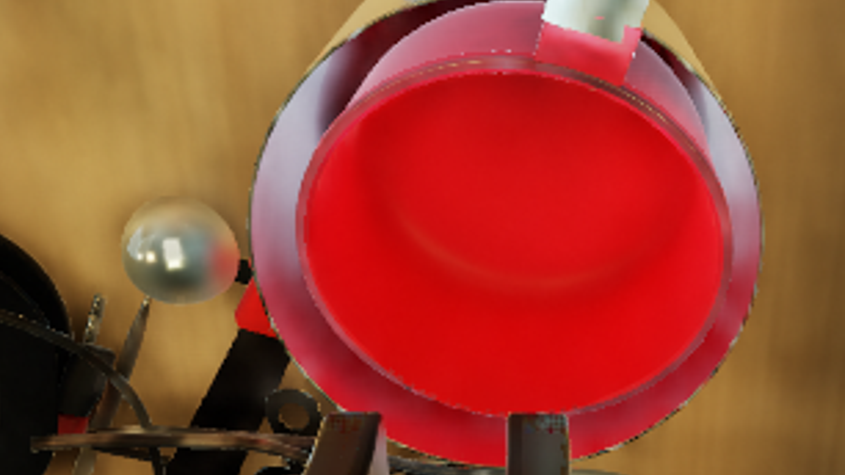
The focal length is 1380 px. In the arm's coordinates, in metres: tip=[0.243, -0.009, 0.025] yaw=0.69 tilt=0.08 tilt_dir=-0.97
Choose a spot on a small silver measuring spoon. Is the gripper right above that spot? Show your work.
Small silver measuring spoon: pixel (205, 255)
Where the gripper would land: (492, 150)
Error right in the picture ≈ -0.056 m
Error up in the picture ≈ -0.022 m
Picture right, in the arm's axes = (cos(yaw), sin(yaw)) = (cos(0.69), sin(0.69)) = (0.771, 0.637)
Picture up, in the arm's axes = (-sin(yaw), cos(yaw)) = (-0.637, 0.771)
Move = error right × picture right + error up × picture up = -0.056 × (0.771, 0.637) + (-0.022) × (-0.637, 0.771) = (-0.029, -0.053) m
Goal = tip + move = (0.243, -0.009) + (-0.029, -0.053) = (0.214, -0.062) m
Length of the move = √((-0.029)² + (-0.053)²) = 0.060 m
Lined up (within 0.02 m)? 0.060 ≥ 0.02, so no
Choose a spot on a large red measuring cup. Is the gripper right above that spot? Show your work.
Large red measuring cup: pixel (592, 197)
Where the gripper would land: (492, 150)
Error right in the picture ≈ 0.019 m
Error up in the picture ≈ -0.010 m
Picture right, in the arm's axes = (cos(yaw), sin(yaw)) = (cos(0.69), sin(0.69)) = (0.771, 0.637)
Picture up, in the arm's axes = (-sin(yaw), cos(yaw)) = (-0.637, 0.771)
Move = error right × picture right + error up × picture up = 0.019 × (0.771, 0.637) + (-0.010) × (-0.637, 0.771) = (0.021, 0.004) m
Goal = tip + move = (0.243, -0.009) + (0.021, 0.004) = (0.264, -0.005) m
Length of the move = √(0.021² + 0.004²) = 0.021 m
Lined up (within 0.02 m)? 0.021 ≥ 0.02, so no
